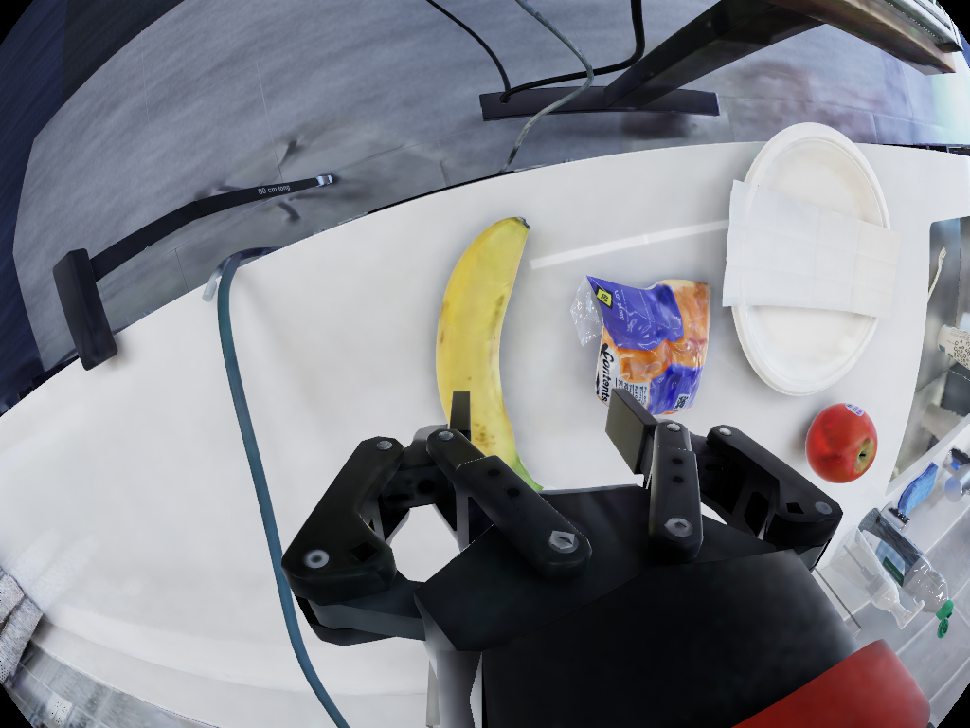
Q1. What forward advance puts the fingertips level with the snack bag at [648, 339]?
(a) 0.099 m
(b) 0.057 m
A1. b

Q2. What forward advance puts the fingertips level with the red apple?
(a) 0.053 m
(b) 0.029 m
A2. a

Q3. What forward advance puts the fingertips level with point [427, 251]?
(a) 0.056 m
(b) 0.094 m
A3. b

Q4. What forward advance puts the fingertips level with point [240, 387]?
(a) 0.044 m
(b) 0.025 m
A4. a

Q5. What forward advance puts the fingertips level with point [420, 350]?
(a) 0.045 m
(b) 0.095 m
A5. b

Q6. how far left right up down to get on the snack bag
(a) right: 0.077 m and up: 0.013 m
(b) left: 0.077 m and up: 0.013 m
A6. a

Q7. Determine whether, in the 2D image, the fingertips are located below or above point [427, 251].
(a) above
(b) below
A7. b

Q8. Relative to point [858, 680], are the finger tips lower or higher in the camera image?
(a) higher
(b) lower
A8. a

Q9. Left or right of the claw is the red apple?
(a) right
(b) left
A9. a

